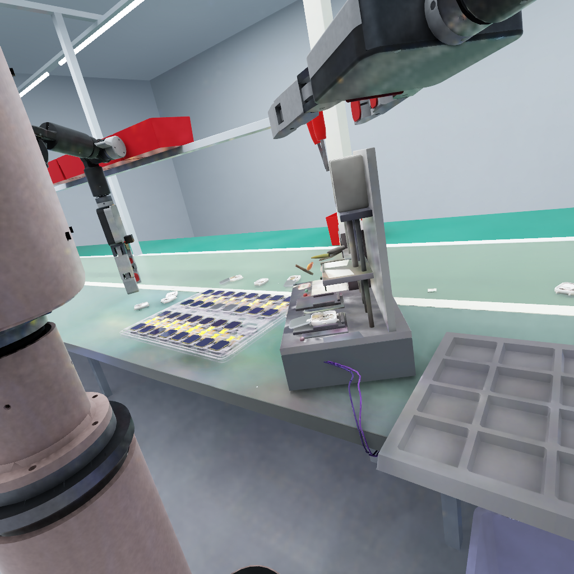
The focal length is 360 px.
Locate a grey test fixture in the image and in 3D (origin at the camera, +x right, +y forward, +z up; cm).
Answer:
[351, 341], at (10.0, 56.4, -8.4)

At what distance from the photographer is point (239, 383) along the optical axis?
2.176 feet

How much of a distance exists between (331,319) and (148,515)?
364mm

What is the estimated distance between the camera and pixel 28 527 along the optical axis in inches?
13.06

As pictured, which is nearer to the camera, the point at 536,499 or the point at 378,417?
the point at 536,499

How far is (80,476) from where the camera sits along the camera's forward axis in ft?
1.111

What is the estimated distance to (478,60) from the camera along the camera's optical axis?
325mm

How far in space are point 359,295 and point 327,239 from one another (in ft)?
3.169

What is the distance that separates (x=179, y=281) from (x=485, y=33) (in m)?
1.346

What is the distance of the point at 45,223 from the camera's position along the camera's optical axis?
27.0 cm

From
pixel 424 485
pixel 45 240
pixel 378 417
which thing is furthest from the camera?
pixel 378 417

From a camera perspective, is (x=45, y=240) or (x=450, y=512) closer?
(x=45, y=240)

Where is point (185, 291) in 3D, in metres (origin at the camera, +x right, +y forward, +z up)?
(-0.365, 1.311, -0.017)

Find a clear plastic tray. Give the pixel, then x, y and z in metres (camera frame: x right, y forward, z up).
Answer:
(258, 325), at (-0.068, 0.860, -0.091)

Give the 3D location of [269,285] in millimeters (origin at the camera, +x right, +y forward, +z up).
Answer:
(-56, 1185, 6)

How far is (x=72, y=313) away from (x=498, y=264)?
1.412 metres

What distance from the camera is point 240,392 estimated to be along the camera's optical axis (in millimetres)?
635

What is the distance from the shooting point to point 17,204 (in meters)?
0.244

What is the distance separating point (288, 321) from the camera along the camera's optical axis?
67.3 centimetres
